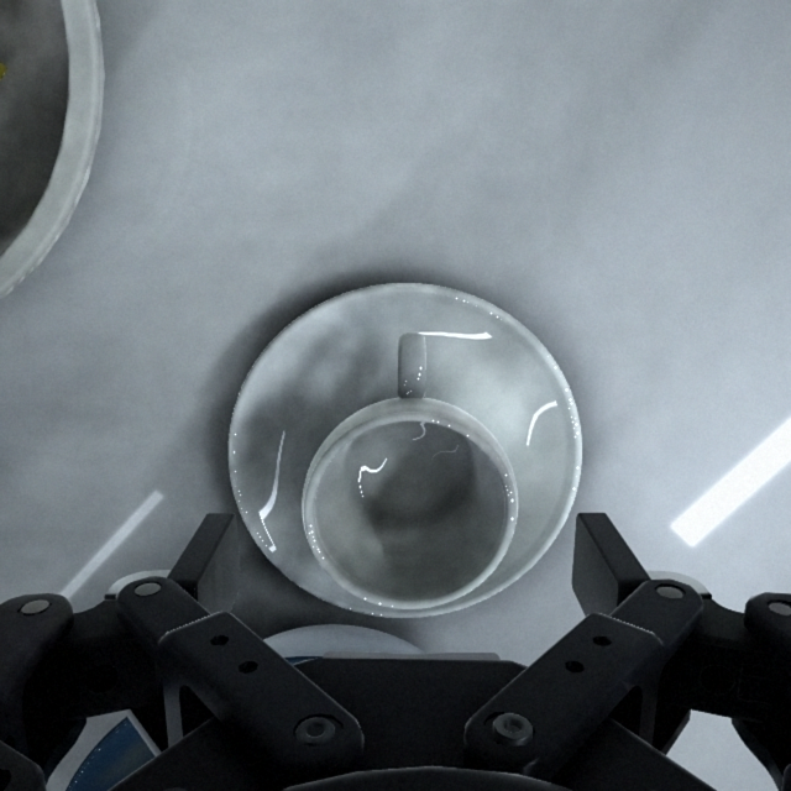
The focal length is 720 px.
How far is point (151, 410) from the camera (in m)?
0.263
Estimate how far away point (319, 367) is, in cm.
25.0
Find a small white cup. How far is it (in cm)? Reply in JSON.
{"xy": [388, 472], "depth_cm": 25.8}
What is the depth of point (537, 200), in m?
0.245
